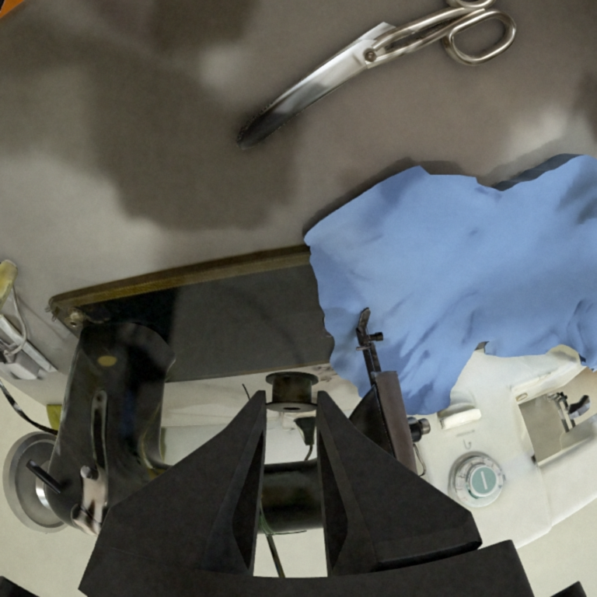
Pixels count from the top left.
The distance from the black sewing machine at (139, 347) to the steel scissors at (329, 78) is 259 millimetres.
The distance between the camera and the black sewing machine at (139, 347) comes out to 257 millimetres.
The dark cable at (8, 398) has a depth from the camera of 182 millimetres.
